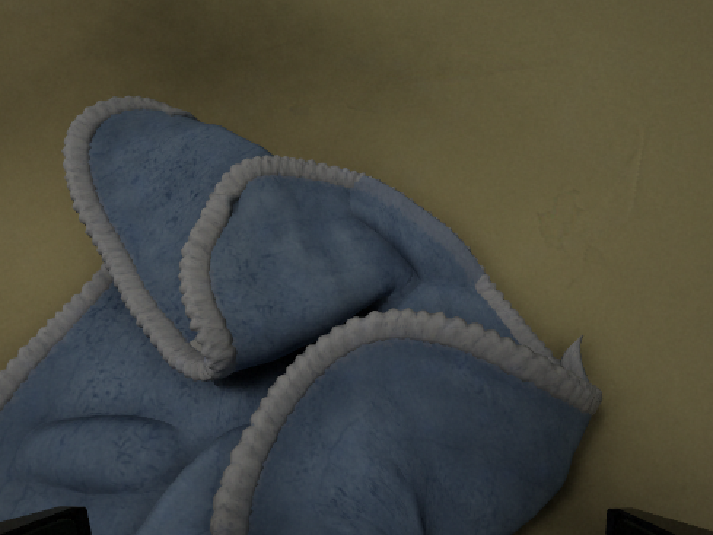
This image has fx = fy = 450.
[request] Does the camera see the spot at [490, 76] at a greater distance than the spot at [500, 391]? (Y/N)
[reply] Y
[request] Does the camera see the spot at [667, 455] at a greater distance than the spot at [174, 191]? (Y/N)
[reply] N
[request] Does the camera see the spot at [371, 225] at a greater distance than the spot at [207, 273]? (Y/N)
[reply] Y
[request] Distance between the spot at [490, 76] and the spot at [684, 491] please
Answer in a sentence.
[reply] The distance separating the spot at [490, 76] and the spot at [684, 491] is roughly 216 mm.
